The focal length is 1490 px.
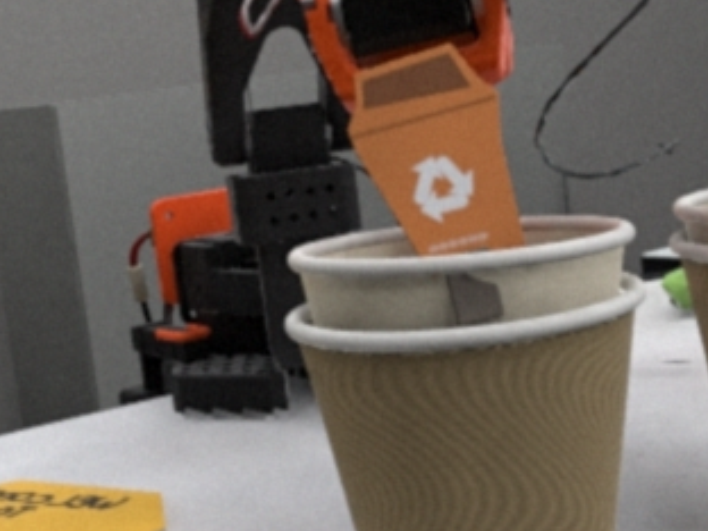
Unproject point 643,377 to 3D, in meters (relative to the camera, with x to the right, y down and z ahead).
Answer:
(0.123, 0.048, 0.634)

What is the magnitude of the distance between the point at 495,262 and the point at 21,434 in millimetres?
398

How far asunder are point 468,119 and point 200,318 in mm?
402

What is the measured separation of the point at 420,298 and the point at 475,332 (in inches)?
0.58

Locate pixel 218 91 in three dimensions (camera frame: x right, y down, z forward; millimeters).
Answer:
(-54, -70, 598)

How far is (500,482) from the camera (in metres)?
0.322

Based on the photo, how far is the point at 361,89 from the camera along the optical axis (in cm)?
31.3

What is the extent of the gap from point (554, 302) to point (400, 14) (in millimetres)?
90

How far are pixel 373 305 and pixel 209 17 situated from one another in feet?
0.946

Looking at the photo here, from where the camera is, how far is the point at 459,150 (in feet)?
1.038

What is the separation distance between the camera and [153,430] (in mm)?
639

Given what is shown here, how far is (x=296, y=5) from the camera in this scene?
587mm

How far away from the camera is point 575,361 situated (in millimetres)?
320

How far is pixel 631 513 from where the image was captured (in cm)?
45.7

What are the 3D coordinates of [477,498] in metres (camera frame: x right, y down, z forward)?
(0.027, 0.051, 0.323)

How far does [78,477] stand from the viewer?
57.3cm

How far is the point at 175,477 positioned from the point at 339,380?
0.243 metres

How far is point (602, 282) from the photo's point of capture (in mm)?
329
